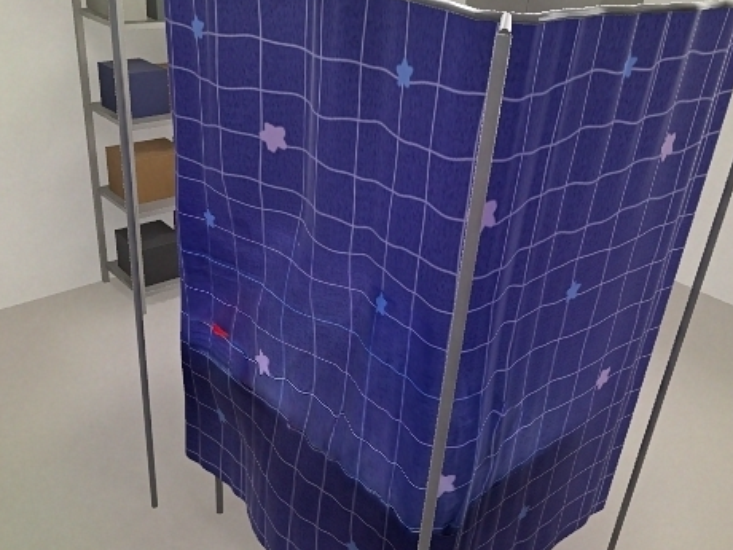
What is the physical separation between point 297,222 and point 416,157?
1.544ft

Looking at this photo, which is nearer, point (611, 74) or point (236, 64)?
point (611, 74)

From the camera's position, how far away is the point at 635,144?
4.980 ft

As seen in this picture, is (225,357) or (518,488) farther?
(225,357)

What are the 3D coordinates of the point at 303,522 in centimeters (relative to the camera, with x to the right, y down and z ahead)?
(-16.0, 62.9, 187.6)

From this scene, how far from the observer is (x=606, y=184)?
1.519 meters

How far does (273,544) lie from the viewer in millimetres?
2025

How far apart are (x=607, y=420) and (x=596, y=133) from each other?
95.8 centimetres

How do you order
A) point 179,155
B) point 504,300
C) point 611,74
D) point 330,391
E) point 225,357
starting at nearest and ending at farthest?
point 611,74
point 504,300
point 330,391
point 179,155
point 225,357

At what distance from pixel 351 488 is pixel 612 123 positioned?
99.5 cm

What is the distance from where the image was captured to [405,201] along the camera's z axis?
137.9 cm

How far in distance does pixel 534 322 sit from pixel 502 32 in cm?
75.5

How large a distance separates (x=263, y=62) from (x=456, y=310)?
75.1cm

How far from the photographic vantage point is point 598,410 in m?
1.983

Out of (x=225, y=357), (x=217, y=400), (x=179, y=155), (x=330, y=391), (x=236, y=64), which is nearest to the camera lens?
(x=236, y=64)

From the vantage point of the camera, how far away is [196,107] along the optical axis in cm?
178.7

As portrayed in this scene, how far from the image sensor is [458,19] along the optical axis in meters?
1.159

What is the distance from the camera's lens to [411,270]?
1411mm

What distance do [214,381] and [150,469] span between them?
0.556 m

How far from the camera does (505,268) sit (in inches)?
54.62

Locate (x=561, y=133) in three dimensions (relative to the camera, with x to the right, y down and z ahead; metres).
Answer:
(0.356, -0.259, 1.341)

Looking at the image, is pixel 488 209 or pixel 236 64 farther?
pixel 236 64

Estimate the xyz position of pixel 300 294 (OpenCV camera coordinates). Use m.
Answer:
(-0.153, 0.044, 1.705)
